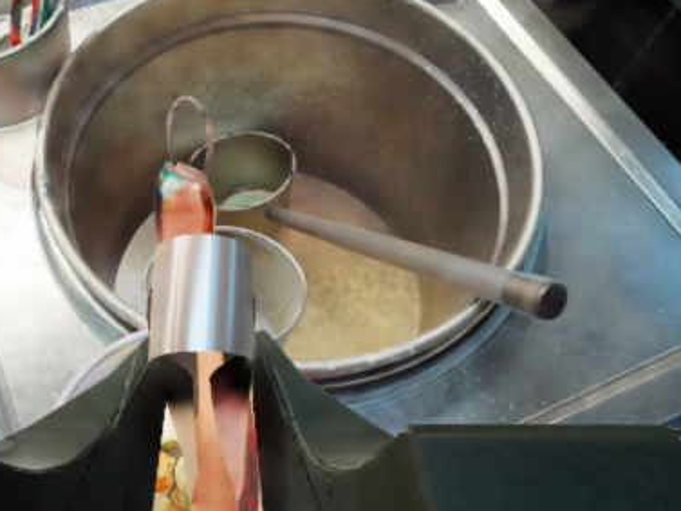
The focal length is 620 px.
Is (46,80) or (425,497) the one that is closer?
(425,497)

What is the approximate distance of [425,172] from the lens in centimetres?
74.3

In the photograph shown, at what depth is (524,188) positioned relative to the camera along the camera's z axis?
55.3cm

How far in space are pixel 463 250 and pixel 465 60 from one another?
0.605 ft

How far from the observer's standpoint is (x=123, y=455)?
9.4 centimetres

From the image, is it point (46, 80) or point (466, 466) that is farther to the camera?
point (46, 80)

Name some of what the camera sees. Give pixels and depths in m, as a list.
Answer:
- long ladle (233,174): 0.834 m

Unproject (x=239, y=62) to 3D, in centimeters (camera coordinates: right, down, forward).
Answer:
(-11.6, -21.5, 70.1)

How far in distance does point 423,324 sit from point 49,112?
48.6cm

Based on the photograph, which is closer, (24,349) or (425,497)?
(425,497)

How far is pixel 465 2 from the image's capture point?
2.300ft

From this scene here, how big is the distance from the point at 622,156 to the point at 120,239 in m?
0.544

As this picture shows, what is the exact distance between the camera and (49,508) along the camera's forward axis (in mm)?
57

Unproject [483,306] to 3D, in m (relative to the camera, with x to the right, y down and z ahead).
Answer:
(0.100, 0.038, 0.471)

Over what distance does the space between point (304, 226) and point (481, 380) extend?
0.254 meters

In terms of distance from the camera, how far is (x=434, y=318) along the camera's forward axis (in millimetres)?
723

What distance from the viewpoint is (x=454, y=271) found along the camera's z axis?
0.472 meters

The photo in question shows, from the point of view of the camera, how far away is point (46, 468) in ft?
0.188
